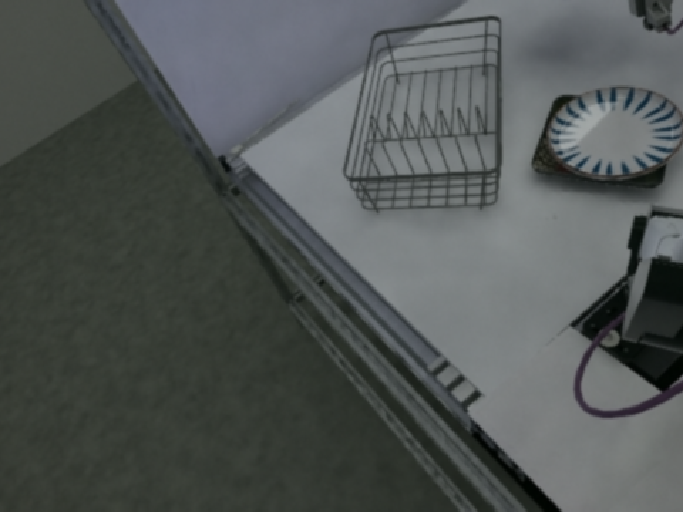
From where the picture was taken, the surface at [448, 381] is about 28.4 inches away.
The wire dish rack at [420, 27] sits 40.1 inches from the camera.
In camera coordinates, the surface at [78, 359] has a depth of 74.2 inches.
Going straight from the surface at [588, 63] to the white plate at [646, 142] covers 10.5 inches.
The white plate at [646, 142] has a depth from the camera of 32.3 inches.
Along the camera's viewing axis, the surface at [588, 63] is 39.5 inches out.
